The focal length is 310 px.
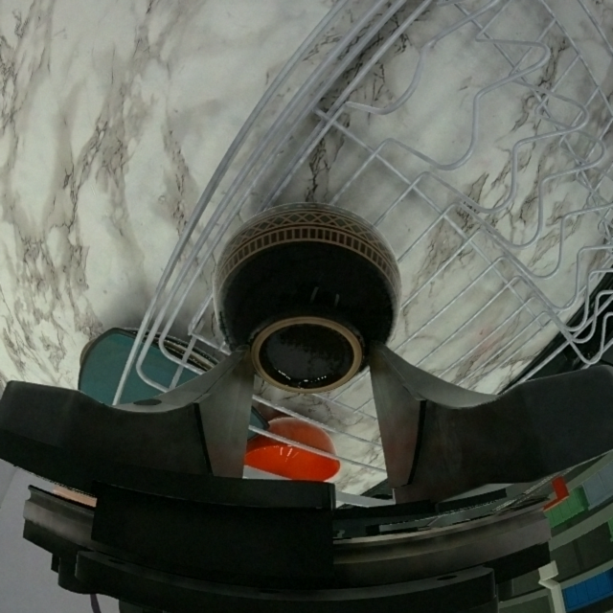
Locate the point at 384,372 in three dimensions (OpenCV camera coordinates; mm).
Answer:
(29, 24, 112)

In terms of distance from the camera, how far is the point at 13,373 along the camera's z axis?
1.122ft

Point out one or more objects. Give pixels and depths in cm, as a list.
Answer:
- black bowl (277,276): 13.5 cm
- white wire dish rack (251,185): 14.6 cm

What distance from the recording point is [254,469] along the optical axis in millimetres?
214

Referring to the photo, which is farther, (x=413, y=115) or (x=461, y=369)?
(x=461, y=369)

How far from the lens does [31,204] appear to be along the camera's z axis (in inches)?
7.71

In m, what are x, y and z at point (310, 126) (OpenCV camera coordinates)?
(0.003, -0.114, 0.177)

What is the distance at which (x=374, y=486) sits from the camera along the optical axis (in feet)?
1.636

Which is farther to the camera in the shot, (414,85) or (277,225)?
(277,225)

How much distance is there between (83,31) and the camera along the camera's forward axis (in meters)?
0.120

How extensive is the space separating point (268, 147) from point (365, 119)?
0.065 metres

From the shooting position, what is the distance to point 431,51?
14.2cm

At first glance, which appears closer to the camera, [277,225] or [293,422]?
[277,225]

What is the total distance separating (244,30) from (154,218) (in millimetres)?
149

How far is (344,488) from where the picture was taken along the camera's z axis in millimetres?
492

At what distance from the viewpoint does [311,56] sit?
150 mm

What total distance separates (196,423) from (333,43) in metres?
0.208

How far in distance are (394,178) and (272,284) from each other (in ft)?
0.406
